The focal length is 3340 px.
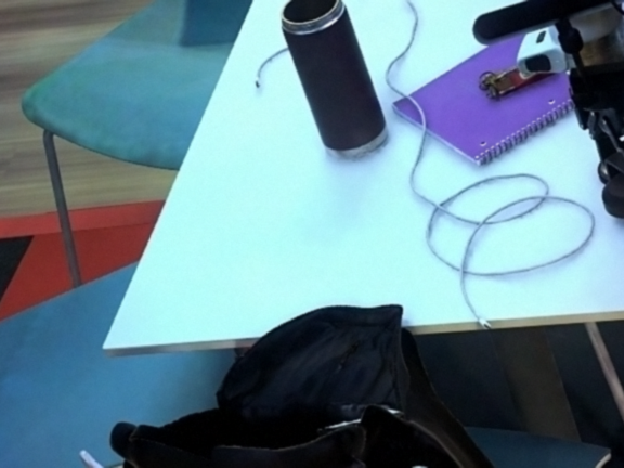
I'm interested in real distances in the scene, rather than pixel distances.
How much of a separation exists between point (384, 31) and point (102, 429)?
25.72 inches

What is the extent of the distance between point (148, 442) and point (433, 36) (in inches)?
38.83

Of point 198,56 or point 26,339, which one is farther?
point 198,56

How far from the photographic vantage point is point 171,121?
195.73 inches

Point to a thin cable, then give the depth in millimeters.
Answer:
(412, 38), 4453 millimeters

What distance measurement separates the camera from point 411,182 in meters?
4.180

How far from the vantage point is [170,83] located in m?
5.063

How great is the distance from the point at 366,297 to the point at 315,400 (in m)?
0.202

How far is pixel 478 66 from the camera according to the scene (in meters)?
4.336

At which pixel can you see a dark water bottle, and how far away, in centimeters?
[327, 90], 420.4 centimeters

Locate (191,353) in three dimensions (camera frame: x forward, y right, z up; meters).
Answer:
(4.483, -0.162, -0.161)

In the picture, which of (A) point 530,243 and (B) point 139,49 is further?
(B) point 139,49

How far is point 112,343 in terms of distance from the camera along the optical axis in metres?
4.105

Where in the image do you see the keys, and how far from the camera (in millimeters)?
(511, 81), 4268 millimeters

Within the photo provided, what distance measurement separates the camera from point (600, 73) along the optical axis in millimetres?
3584

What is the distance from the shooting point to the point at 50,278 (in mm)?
5625

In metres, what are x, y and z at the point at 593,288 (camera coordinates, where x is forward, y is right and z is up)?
(3.908, 0.329, -0.064)

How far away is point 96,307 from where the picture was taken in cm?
463.9

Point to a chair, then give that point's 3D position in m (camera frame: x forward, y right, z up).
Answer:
(605, 359), at (4.591, 0.403, -0.172)

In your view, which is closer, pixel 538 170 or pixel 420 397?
pixel 420 397

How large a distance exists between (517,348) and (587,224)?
16.43 inches
